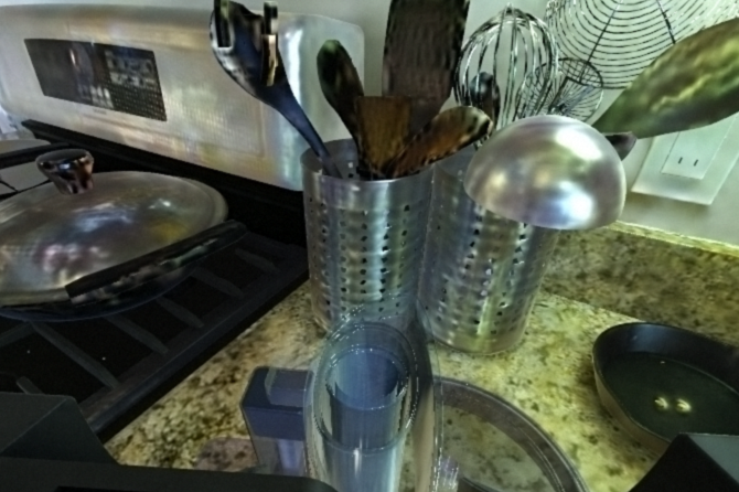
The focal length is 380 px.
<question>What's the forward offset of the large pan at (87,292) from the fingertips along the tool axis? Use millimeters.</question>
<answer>115</answer>
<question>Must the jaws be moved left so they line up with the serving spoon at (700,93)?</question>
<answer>nope</answer>
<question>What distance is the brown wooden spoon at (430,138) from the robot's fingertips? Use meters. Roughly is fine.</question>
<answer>0.23</answer>
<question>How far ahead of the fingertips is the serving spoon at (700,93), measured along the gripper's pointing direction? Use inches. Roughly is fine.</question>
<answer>6</answer>
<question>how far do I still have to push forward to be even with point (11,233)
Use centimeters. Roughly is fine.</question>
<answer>20</answer>
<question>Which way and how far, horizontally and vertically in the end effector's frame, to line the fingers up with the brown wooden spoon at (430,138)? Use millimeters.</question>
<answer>right by 42 and up by 121</answer>
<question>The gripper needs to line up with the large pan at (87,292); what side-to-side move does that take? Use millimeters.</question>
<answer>left by 193</answer>
